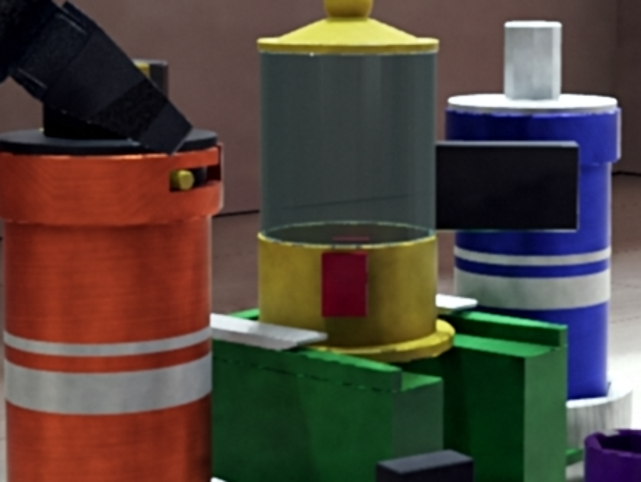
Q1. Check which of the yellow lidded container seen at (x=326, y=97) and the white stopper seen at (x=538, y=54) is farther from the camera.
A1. Farther: the white stopper

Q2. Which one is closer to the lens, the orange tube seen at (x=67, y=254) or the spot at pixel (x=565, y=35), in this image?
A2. The orange tube seen at (x=67, y=254), I think.

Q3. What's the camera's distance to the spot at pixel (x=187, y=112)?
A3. Roughly 163.5 cm.

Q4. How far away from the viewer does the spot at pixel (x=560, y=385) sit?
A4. The spot at pixel (x=560, y=385) sits about 73.8 cm away.

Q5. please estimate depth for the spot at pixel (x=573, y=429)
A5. Close to 80.2 cm.

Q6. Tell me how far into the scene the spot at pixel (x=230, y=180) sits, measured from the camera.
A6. It's 167.5 cm away.

